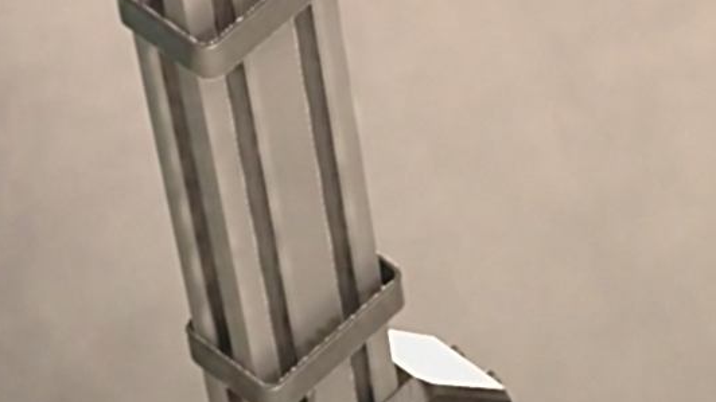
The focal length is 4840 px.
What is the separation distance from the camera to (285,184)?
102.7 cm

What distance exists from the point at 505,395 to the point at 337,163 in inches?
4.92

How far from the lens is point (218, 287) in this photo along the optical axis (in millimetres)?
1054

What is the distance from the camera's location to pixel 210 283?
1053mm

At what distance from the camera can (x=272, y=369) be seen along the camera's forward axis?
1063 millimetres

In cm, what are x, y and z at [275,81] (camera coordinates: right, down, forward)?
(-1.7, -2.5, 100.2)

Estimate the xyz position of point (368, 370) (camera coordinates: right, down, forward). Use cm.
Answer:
(0.2, 3.9, 110.3)

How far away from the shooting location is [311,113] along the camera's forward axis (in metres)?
1.03

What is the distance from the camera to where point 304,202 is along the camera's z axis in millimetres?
1036

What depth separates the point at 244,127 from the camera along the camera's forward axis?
101.2cm

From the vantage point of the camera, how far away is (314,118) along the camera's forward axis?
103.3 cm

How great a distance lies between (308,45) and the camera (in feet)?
3.33

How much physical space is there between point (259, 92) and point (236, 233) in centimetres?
3.7

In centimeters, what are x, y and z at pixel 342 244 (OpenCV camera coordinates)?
(-0.3, 0.9, 106.6)

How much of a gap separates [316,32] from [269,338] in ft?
0.27
